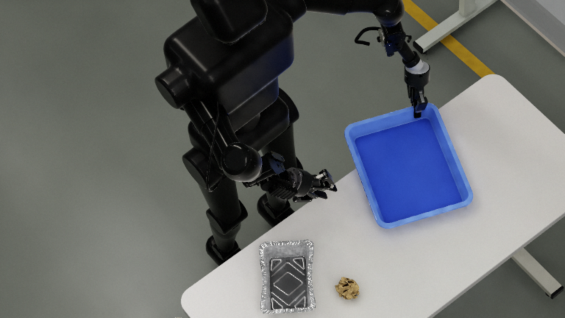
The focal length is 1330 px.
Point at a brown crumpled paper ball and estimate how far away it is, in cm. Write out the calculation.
Location: (345, 285)
Opposite edges: (335, 284), (359, 292)
Size in pixels = √((359 - 335)² + (292 - 284)²) = 25 px
Real size ≈ 6.9 cm
Depth = focal length × real size / size in pixels = 1330 × 6.9 / 25 = 367.1 cm
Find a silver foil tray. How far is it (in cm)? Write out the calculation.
Location: (284, 274)
Opposite edges: (261, 277), (311, 275)
Size in pixels = √((311 - 261)² + (277 - 275)²) = 50 px
Real size ≈ 14.0 cm
Depth = focal length × real size / size in pixels = 1330 × 14.0 / 50 = 372.4 cm
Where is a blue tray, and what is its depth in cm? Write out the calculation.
Location: (426, 182)
Opposite edges: (361, 182), (454, 148)
Size in pixels = √((454 - 361)² + (182 - 148)²) = 99 px
Real size ≈ 29.4 cm
Depth = focal length × real size / size in pixels = 1330 × 29.4 / 99 = 395.0 cm
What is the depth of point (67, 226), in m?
4.80
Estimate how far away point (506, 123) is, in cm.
398.5
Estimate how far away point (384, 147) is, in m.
3.97
